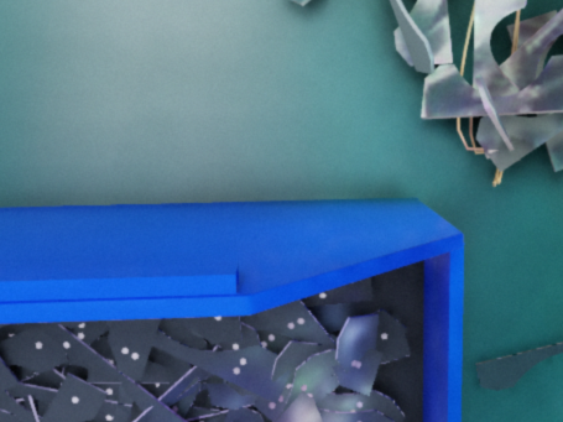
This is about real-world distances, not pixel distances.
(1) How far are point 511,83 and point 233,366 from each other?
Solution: about 0.100 metres
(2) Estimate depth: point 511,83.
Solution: about 0.181 metres
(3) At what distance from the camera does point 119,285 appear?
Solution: about 0.109 metres
